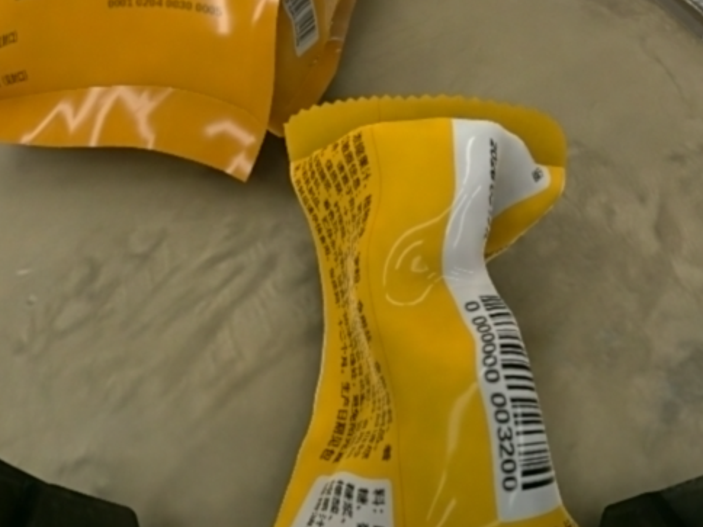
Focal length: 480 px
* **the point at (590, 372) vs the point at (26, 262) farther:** the point at (26, 262)
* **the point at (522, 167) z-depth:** 0.07m
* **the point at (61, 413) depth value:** 0.09m
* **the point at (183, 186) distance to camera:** 0.13m
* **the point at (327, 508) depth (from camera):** 0.06m
